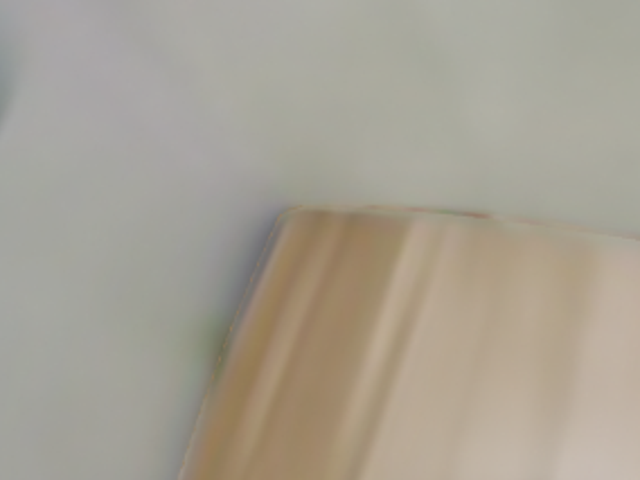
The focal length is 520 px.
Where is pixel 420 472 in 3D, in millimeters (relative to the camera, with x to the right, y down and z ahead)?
(28, 68, 140)

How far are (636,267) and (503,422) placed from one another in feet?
0.22

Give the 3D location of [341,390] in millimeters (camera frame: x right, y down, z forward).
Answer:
(6, 50, 166)

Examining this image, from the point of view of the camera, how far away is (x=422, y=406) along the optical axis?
151 millimetres

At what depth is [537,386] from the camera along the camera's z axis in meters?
0.14

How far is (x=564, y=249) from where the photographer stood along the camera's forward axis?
0.518 feet

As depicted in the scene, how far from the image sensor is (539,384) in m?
0.14

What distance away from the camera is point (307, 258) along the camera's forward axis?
20.4 cm

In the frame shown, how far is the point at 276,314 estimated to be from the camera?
196mm

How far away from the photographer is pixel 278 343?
0.19m

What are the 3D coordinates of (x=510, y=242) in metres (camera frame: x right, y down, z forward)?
(0.064, 0.000, 0.168)

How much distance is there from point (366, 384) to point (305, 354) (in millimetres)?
27

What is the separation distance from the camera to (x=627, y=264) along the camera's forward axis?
5.70 inches

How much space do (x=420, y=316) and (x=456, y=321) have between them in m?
0.01

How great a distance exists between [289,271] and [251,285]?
1.8 cm

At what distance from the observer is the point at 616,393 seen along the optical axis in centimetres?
12.6
